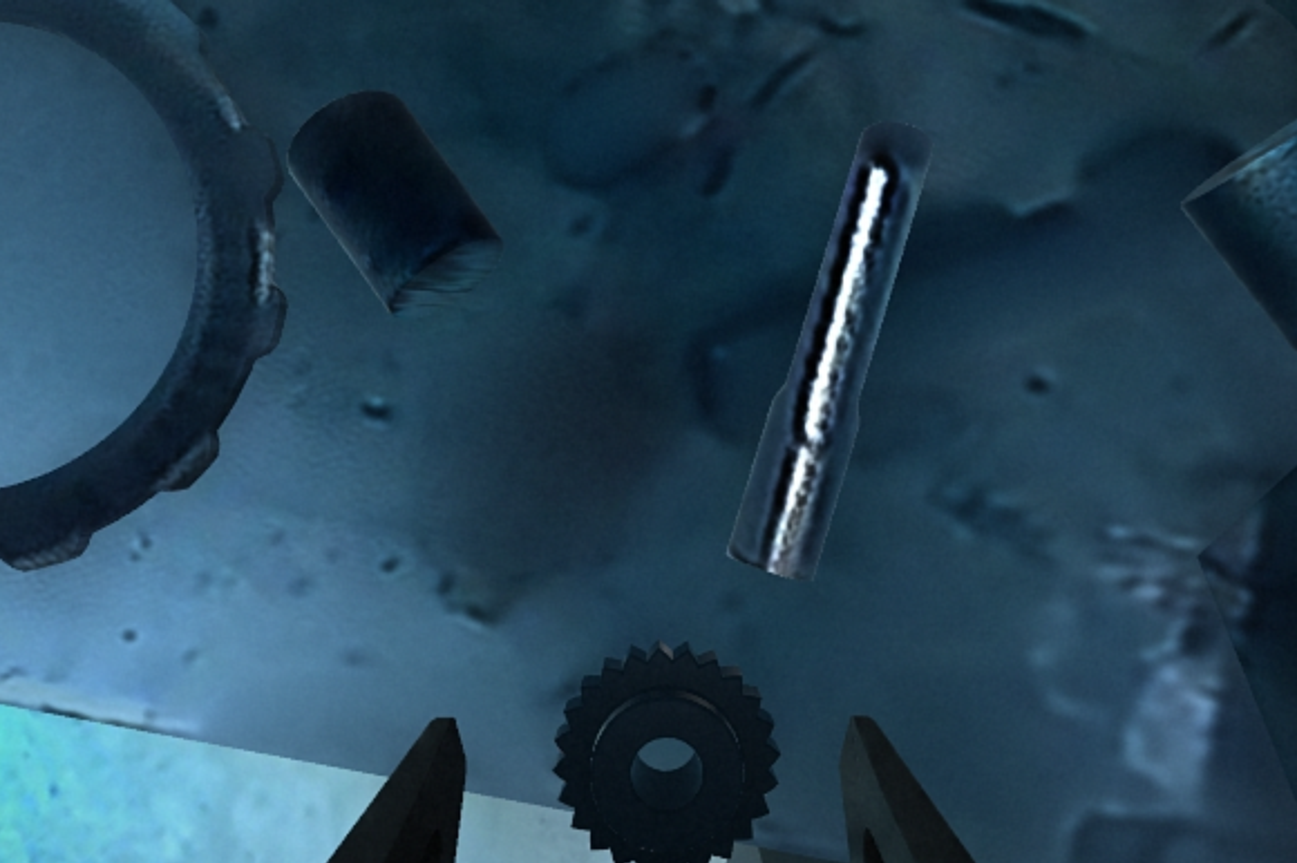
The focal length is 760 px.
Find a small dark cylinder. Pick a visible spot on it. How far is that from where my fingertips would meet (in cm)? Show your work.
Where the fingertips would meet: at (652, 738), depth ≈ 12.1 cm
Small dark cylinder: at (408, 211), depth ≈ 12.5 cm
Ahead = object depth − fingertip depth = 12.5 − 12.1 = 0.4 cm
Right of the fingertips ≈ -4.0 cm
Down from the fingertips ≈ -8.5 cm
Straight-line distance = √(ahead² + right² + down²) = √(0.4² + (-4.0)² + (-8.5)²) = 9.4 cm
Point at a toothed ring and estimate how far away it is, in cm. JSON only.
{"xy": [162, 59], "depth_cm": 14.5}
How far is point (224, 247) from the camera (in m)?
0.144
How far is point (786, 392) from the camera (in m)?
0.136
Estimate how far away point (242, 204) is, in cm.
14.5
